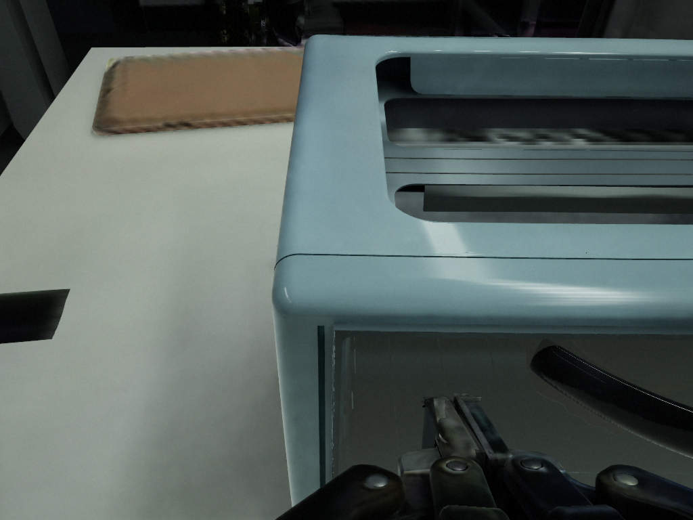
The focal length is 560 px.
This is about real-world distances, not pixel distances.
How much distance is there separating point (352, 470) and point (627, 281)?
88mm

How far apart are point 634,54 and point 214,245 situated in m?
0.335

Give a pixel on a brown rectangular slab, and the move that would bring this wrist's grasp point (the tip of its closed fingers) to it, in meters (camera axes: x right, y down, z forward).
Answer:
[212, 94], offset (-0.191, -0.249, 0.498)

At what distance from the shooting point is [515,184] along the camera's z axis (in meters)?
0.221

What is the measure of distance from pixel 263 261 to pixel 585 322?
33.9cm

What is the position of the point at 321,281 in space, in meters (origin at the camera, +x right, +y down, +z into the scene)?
(-0.007, 0.006, 0.147)

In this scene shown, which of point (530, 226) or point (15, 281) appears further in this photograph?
point (15, 281)

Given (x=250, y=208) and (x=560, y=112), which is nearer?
(x=560, y=112)

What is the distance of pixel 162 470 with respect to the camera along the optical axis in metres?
0.321

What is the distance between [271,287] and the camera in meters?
0.438

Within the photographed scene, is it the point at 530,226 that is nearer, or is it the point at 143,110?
the point at 530,226

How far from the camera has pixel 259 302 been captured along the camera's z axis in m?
0.425

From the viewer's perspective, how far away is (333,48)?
0.263m

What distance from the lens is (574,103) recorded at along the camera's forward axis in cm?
29.0

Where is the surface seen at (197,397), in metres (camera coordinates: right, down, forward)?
(-0.095, 0.087, 0.359)

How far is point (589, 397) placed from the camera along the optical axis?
0.147m

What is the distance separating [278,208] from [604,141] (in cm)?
29.8

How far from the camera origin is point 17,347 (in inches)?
15.19
